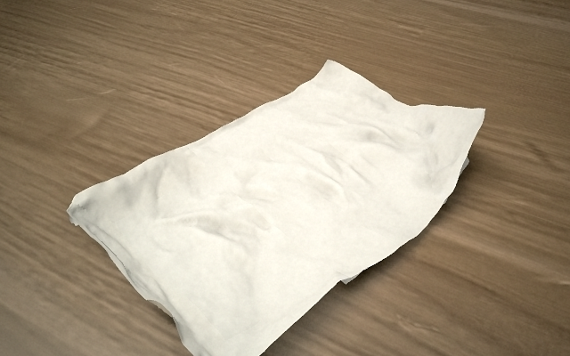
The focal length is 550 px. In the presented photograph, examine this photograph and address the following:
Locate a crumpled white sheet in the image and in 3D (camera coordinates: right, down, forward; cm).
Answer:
(253,271), at (-1.2, 3.5, 20.5)

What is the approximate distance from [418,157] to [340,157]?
3.4 centimetres

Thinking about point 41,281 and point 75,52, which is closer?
point 41,281

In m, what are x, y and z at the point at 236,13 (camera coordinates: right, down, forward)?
(-0.030, -0.102, 0.339)

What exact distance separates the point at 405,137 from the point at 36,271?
16.5 cm

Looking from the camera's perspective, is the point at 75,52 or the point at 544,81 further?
the point at 75,52

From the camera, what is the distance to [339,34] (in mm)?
318

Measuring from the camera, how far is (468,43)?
30.6 centimetres

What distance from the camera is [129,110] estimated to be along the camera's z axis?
10.91 inches

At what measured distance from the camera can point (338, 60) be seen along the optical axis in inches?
11.79

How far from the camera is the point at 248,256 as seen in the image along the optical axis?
0.679 ft

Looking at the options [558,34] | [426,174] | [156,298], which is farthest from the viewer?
[558,34]

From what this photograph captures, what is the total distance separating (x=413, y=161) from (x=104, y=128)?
14.9 centimetres

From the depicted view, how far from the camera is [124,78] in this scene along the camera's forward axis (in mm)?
297

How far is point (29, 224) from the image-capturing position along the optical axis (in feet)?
0.746

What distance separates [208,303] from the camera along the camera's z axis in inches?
7.56

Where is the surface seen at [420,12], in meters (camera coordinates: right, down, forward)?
(0.082, -0.100, 0.330)

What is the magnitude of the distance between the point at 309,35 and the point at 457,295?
0.182 m
